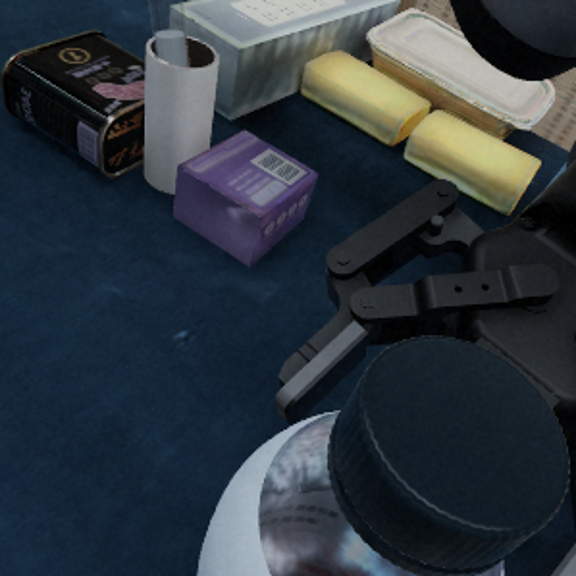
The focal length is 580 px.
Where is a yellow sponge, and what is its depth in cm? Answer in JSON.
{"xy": [478, 155], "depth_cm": 50.5}
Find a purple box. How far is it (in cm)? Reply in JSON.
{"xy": [218, 203], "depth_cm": 37.3}
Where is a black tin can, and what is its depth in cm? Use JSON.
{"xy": [103, 126], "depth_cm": 37.9}
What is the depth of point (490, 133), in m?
0.551
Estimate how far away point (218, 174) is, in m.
0.378
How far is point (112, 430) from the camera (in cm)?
29.2
